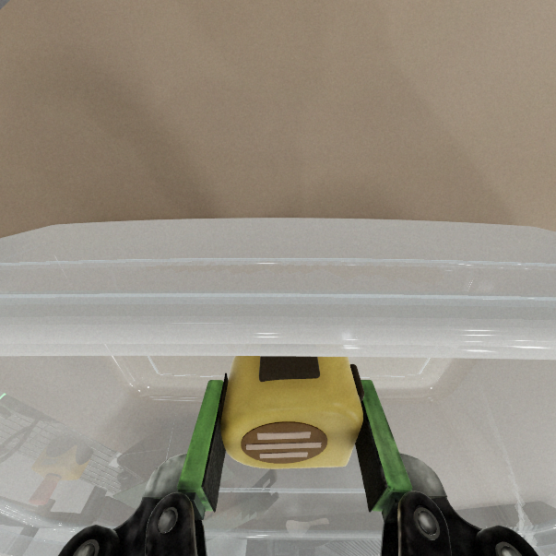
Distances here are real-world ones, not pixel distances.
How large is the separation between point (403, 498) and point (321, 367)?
4.2 cm

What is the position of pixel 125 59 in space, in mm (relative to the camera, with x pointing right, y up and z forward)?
(-63, 92, 94)

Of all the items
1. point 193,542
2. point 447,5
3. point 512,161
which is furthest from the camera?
point 512,161

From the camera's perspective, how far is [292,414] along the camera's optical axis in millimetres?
82

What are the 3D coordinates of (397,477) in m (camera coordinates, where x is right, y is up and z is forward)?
(0.038, -0.063, 0.074)

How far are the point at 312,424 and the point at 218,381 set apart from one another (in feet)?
0.138

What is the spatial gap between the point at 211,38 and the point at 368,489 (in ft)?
0.603

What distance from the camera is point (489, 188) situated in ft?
0.391

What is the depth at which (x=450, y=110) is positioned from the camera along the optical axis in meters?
0.101

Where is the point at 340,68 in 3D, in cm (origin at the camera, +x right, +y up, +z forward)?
(2.7, 8.9, 9.4)

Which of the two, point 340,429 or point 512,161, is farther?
point 512,161

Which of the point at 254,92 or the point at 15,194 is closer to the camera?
the point at 254,92

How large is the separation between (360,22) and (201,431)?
6.59 inches

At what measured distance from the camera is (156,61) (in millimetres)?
94

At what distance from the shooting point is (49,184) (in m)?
0.123

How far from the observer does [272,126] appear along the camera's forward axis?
10.6 cm

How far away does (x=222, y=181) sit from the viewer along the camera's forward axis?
120 mm

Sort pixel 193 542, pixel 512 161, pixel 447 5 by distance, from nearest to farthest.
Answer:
pixel 193 542
pixel 447 5
pixel 512 161

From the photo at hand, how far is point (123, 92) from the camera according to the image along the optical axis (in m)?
0.101

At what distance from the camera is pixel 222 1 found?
0.277 feet

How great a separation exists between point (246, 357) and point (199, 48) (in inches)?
5.13

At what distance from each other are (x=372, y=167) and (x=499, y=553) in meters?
0.139

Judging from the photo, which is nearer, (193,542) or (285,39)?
(193,542)
